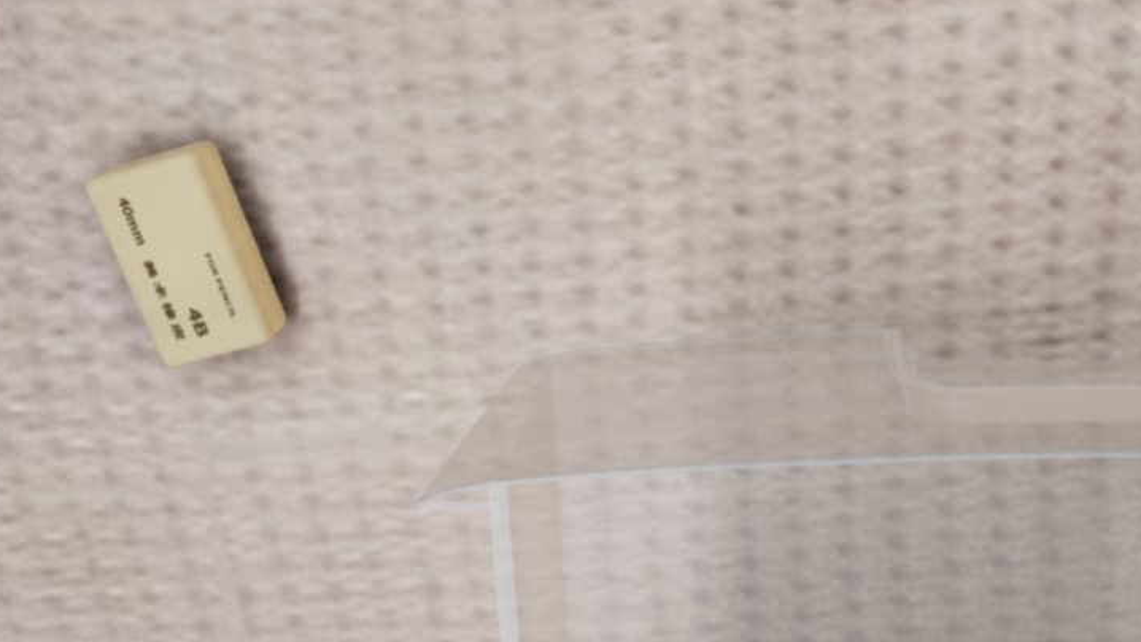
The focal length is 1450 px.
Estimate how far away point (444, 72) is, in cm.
30.3
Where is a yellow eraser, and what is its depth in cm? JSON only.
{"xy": [201, 304], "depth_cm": 30.6}
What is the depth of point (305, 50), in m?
0.302
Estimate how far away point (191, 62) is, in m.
0.304
